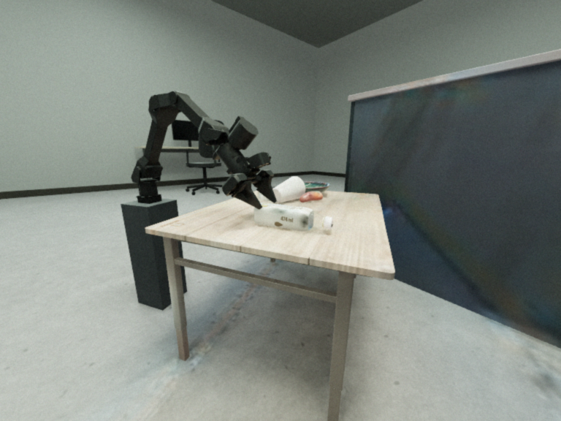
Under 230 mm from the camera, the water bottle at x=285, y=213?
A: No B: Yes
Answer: A: No
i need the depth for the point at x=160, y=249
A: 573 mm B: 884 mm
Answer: B: 884 mm
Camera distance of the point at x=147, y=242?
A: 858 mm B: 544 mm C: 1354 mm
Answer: A: 858 mm
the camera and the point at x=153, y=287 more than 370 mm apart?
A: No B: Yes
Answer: B: Yes
